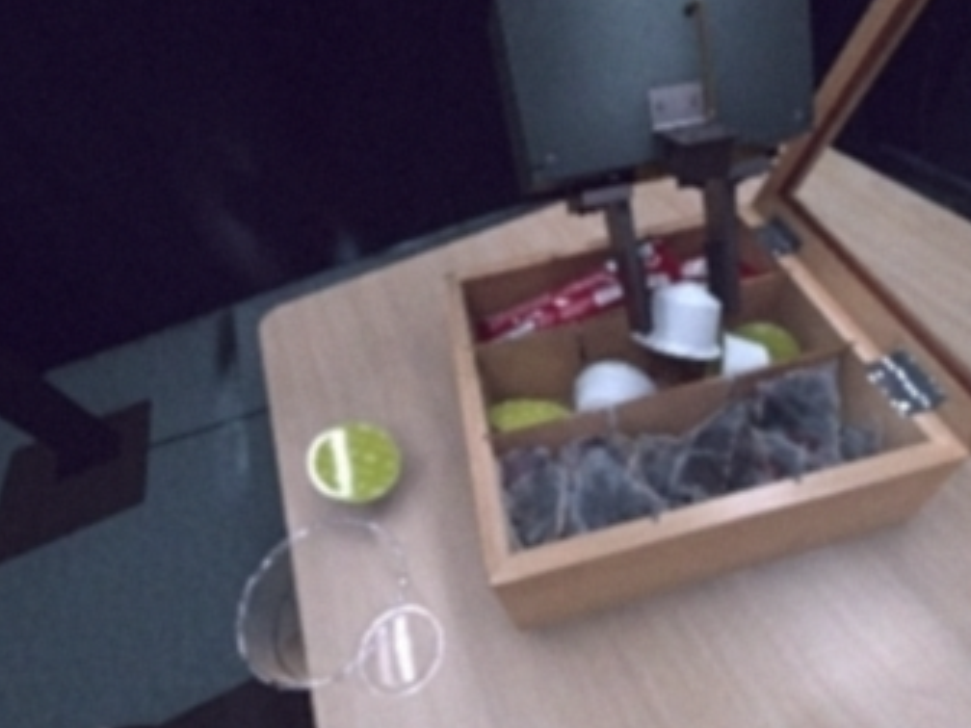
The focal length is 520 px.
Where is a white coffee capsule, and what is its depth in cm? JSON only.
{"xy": [674, 307], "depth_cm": 28.4}
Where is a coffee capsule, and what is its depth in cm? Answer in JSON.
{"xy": [368, 452], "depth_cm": 33.1}
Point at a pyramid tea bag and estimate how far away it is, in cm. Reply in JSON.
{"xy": [741, 449], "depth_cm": 25.9}
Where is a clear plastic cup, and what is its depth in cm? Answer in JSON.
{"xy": [345, 619], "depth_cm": 27.4}
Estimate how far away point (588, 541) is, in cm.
23.3
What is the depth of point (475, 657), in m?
0.28
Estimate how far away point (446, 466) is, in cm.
35.6
